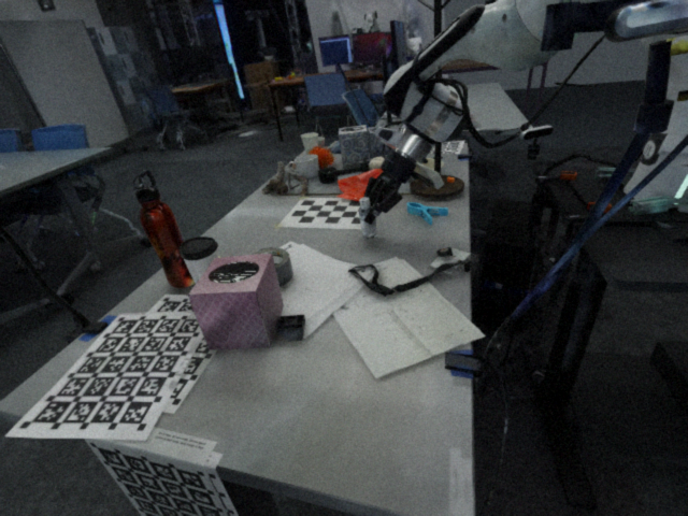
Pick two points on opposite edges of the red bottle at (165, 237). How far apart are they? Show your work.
True size: about 20.4 cm
Edges: (150, 203), (188, 286)
Size in the image = sqrt((188 - 150)^2 + (286 - 203)^2) = 91 px
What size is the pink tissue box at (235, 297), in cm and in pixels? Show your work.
True size: about 17.0 cm
Edges: (232, 255), (239, 349)
Size in the image = sqrt((239 - 232)^2 + (349 - 255)^2) = 94 px
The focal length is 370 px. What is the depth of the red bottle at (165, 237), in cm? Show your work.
Depth = focal length * true size / size in the image = 370 * 20.4 / 91 = 82.9 cm
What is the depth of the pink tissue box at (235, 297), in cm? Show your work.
Depth = focal length * true size / size in the image = 370 * 17.0 / 94 = 66.9 cm
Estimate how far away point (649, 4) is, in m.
0.26
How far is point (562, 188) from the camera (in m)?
0.91
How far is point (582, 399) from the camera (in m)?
1.22
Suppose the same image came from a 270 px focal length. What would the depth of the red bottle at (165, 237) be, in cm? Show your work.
Depth = focal length * true size / size in the image = 270 * 20.4 / 91 = 60.5 cm
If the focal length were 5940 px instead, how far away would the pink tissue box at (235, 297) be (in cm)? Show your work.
Depth = focal length * true size / size in the image = 5940 * 17.0 / 94 = 1074.3 cm
